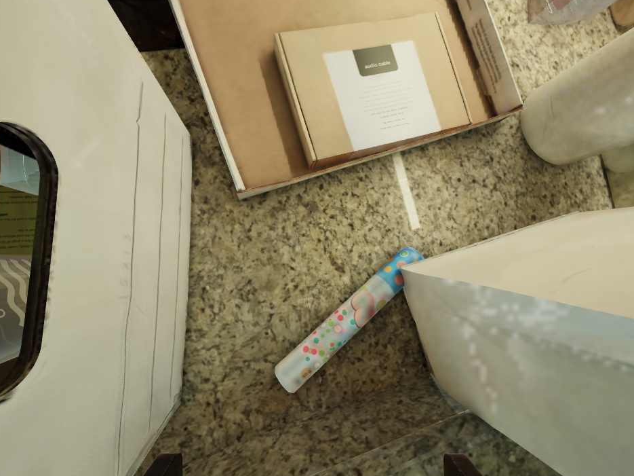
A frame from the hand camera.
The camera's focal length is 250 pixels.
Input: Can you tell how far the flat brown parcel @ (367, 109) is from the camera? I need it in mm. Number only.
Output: 313
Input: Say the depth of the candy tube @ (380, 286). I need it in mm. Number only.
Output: 293
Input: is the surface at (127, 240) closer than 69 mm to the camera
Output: No
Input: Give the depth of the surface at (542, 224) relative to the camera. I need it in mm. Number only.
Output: 303
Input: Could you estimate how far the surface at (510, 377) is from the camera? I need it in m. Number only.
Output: 0.172
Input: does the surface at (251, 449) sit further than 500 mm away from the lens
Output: No
